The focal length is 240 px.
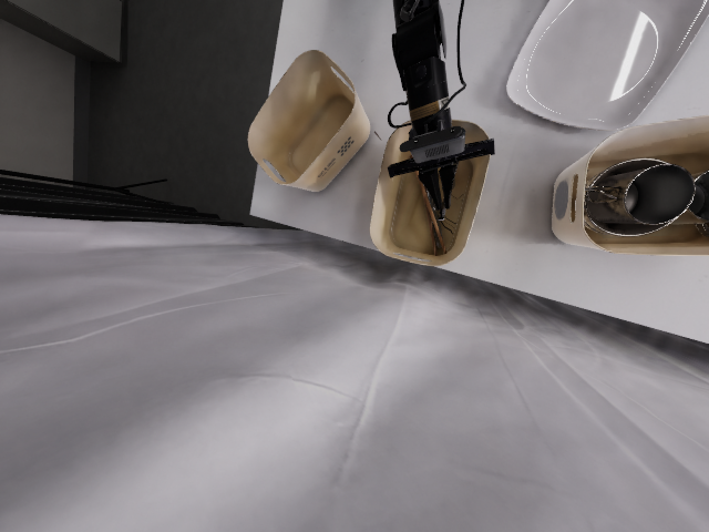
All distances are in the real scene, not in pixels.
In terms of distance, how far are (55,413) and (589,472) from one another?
1.107 ft

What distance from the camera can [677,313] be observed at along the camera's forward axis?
0.45 meters

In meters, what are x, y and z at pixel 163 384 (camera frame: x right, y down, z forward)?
(-0.125, 0.077, 0.160)

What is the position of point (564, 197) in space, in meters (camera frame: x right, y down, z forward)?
(0.369, -0.120, 0.430)

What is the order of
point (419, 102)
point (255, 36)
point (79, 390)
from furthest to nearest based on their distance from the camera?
point (255, 36)
point (419, 102)
point (79, 390)

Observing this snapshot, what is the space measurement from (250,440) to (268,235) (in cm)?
78.7

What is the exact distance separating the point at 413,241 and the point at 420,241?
1.5 cm

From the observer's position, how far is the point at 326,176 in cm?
59.4

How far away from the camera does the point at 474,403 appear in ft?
0.77

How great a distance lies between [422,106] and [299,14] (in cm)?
55.8

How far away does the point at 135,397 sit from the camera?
0.15m

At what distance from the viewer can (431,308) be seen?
465mm

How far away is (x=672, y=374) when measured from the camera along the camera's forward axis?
0.44 meters

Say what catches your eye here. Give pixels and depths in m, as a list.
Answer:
- gray metal cup (671, 192): 0.363 m
- cream bin (326, 132): 0.631 m

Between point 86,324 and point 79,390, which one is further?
point 86,324

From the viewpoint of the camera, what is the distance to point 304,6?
0.62 meters

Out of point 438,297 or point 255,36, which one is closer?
point 438,297

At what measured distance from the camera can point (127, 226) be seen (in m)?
0.47
